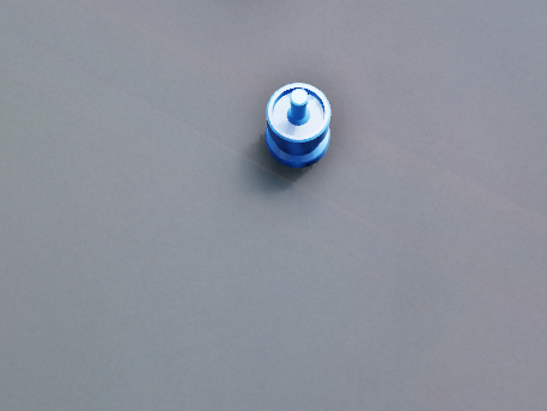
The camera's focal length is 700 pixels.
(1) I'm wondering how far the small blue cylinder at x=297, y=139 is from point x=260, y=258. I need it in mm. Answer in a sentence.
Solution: The estimated distance from the small blue cylinder at x=297, y=139 to point x=260, y=258 is 27 mm.
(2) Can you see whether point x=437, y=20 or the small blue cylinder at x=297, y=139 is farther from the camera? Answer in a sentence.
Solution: Of point x=437, y=20 and the small blue cylinder at x=297, y=139, the one with the larger depth is point x=437, y=20.
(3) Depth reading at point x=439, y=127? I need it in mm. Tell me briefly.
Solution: Point x=439, y=127 sits 155 mm from the camera.
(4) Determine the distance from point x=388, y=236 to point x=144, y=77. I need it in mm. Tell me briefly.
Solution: The straight-line distance between point x=388, y=236 and point x=144, y=77 is 66 mm.
